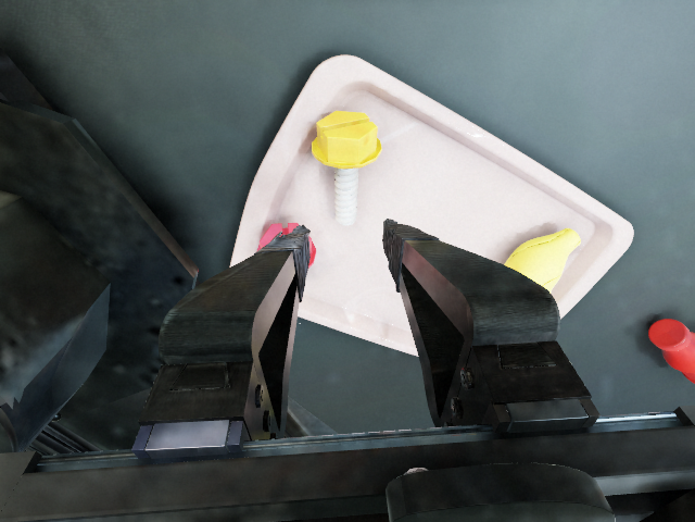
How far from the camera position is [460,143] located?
19.0cm

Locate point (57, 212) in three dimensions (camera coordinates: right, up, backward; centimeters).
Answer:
(-13.2, 2.2, -16.3)

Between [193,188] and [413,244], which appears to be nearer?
[413,244]

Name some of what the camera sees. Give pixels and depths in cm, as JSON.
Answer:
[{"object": "yellow toy bolt", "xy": [357, 143], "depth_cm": 15.5}]

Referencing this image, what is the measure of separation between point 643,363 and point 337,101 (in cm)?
33.9

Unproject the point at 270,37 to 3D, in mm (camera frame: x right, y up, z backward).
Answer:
(-34, 100, -161)

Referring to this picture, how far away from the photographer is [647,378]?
0.323 meters

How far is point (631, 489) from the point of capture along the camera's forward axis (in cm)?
6.5

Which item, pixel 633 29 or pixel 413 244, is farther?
pixel 633 29

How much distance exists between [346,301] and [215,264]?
9.0cm

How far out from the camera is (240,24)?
0.158 metres

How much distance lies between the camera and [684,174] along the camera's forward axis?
0.211 m

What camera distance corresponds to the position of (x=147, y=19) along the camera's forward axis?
0.507ft

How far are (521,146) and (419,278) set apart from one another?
5.22 inches

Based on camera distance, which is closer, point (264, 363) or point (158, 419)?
point (158, 419)

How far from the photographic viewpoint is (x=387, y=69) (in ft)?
0.561

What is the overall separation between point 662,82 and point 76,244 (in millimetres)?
301

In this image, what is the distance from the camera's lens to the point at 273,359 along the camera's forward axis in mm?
110
